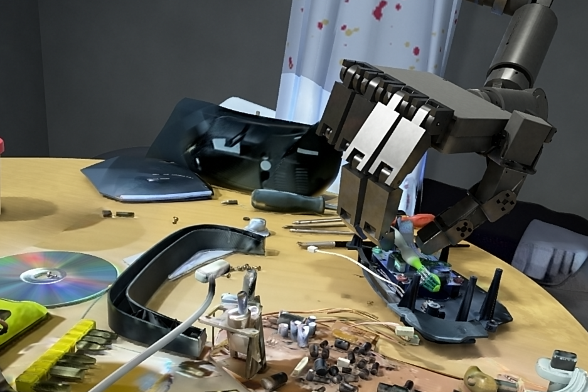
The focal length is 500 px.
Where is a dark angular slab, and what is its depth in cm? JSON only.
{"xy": [142, 171], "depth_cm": 75.0}
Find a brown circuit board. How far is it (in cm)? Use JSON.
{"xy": [268, 354], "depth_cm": 37.0}
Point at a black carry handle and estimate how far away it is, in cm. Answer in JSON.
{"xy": [150, 269], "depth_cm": 43.7}
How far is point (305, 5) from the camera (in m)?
1.87
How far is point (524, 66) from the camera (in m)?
0.67
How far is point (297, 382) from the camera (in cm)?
33.9
